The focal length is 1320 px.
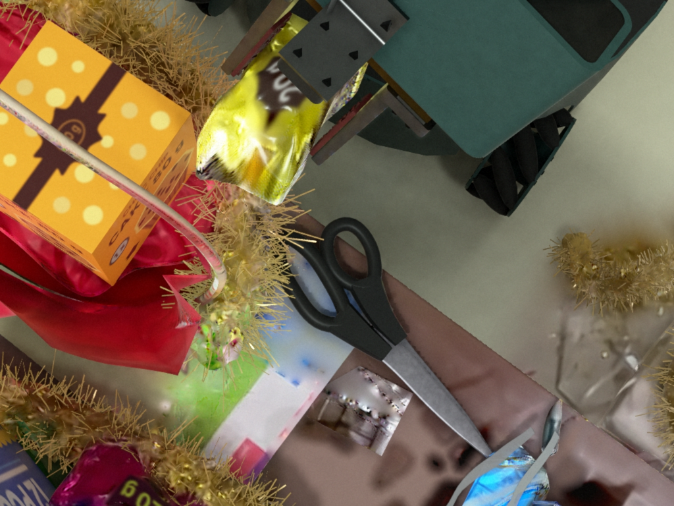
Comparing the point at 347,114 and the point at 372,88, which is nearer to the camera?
the point at 347,114

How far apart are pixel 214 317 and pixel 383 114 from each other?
70.6cm

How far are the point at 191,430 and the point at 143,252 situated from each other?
11.9 centimetres

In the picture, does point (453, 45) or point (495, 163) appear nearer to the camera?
point (453, 45)

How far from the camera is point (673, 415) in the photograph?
1.474m

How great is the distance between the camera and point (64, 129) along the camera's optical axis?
63.5 centimetres

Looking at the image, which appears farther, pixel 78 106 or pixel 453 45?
pixel 78 106

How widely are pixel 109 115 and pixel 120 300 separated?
0.150 m

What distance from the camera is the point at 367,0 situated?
517 millimetres

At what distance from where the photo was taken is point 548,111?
1.402 meters

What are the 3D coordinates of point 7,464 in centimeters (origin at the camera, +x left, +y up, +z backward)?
(16.8, -10.8, -67.7)

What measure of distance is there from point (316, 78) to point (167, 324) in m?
0.234

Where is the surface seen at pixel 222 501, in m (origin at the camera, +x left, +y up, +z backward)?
(0.062, -0.134, -0.713)

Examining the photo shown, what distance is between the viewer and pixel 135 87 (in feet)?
2.101

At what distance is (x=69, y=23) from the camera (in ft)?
2.412

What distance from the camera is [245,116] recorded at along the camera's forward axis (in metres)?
0.600

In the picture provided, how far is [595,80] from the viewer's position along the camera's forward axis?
1386 mm
